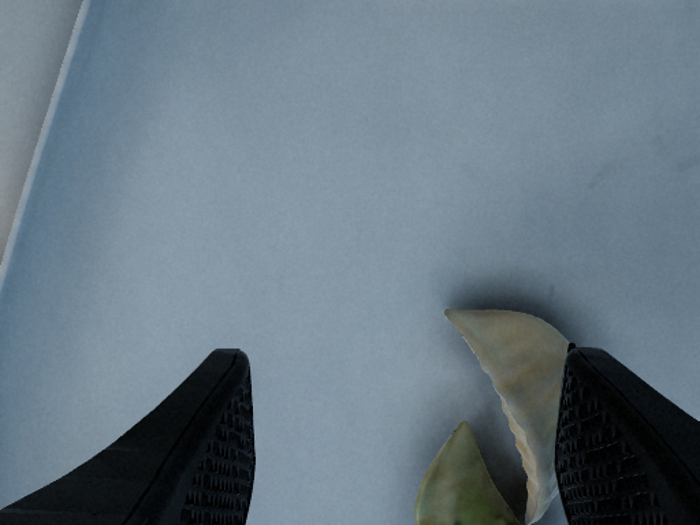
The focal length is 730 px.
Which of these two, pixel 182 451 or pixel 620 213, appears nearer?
pixel 182 451

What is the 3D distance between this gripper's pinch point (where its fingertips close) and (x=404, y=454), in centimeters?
7.4

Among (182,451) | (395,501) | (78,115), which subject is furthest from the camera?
(395,501)

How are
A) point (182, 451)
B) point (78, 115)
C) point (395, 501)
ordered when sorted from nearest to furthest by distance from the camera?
point (182, 451)
point (78, 115)
point (395, 501)

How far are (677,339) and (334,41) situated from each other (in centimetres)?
11.5

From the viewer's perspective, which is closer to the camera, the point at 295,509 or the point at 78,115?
the point at 78,115

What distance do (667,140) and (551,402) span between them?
0.07m

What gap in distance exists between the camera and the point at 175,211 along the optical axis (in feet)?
0.60

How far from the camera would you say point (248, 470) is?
0.391 ft

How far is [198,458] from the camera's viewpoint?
9.0 cm

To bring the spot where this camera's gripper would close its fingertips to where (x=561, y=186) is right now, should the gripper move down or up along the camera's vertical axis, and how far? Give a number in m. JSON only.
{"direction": "up", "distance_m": 0.041}

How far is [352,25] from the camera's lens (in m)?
0.18

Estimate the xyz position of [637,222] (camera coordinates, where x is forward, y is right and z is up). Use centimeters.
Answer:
(18.3, 7.2, 1.0)

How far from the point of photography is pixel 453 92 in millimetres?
180

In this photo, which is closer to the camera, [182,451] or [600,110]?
[182,451]

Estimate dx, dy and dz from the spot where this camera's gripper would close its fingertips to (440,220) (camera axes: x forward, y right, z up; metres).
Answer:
(0.060, 0.014, 0.033)

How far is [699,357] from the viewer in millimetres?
188

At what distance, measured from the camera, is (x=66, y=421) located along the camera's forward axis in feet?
0.61

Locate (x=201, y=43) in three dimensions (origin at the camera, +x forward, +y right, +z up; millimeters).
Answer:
(177, -36, 53)

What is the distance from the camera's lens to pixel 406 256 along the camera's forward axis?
0.18 metres

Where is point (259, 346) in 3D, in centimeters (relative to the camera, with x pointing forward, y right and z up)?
(18.7, -2.3, -2.1)

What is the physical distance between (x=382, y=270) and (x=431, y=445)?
0.05 meters

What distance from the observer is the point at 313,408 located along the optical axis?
7.42 inches

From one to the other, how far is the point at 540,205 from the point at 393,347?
5.2 centimetres

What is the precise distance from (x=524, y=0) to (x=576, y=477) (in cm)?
11.8

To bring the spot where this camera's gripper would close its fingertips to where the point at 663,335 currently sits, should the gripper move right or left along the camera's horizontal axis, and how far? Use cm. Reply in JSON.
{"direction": "right", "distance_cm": 7.2}

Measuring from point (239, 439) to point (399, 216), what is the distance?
87mm
